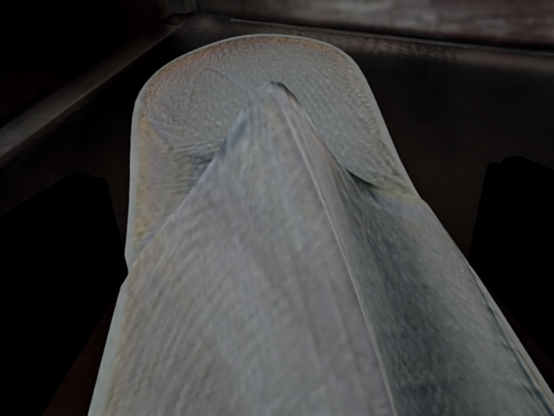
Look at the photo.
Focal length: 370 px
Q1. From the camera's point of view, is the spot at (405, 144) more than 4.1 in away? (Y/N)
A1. Y.

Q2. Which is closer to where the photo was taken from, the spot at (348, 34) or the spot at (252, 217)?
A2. The spot at (252, 217).

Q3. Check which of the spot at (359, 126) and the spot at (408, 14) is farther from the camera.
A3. The spot at (408, 14).

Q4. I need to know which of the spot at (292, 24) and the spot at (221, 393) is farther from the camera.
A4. The spot at (292, 24).

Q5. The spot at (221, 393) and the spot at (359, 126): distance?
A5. 4.8 in.

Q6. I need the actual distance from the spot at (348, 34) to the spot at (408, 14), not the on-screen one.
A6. 1.8 in.

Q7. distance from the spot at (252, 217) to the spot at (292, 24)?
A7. 9.9 in.

